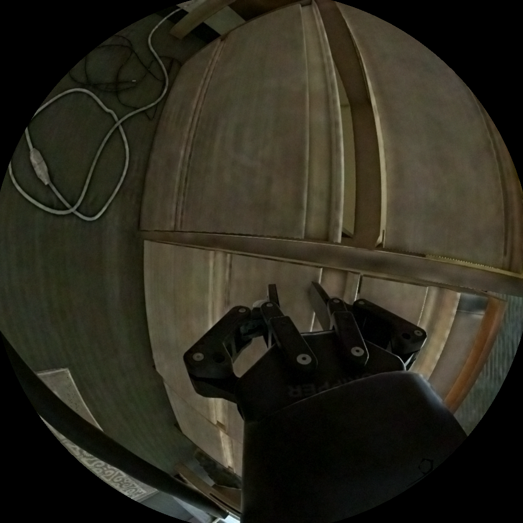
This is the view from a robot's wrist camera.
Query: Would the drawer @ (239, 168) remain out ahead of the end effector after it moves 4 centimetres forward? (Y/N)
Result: Y
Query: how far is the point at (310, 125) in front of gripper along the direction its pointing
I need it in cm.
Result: 7 centimetres
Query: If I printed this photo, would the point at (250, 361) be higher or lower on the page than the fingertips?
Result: Lower
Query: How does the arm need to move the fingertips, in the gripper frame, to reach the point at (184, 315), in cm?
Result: Left 17 centimetres; down 11 centimetres; forward 11 centimetres
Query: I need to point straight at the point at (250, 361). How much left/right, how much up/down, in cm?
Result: Left 4 centimetres; down 12 centimetres
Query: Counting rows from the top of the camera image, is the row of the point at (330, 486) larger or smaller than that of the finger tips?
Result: Larger
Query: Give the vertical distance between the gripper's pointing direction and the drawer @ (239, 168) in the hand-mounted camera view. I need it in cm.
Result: Up 13 centimetres
